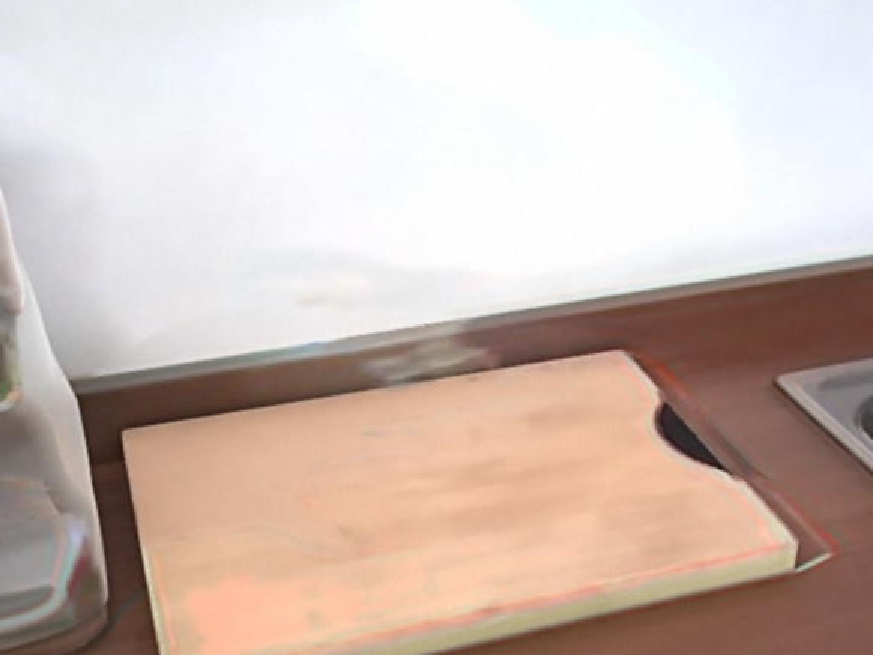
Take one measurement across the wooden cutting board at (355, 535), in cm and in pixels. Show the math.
True span: about 33.5 cm
Endpoints: (145, 572), (728, 471)
Apparent span = sqrt((728 - 145)^2 + (572 - 471)^2) = 592 px
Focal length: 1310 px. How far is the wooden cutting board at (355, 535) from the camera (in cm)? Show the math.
Depth = focal length * true span / apparent span = 1310 * 33.5 / 592 = 74.1 cm
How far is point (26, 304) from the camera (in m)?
0.609
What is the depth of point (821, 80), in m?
0.890
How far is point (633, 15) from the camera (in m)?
0.819
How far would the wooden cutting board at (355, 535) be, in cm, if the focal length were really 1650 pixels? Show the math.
Depth = focal length * true span / apparent span = 1650 * 33.5 / 592 = 93.4 cm
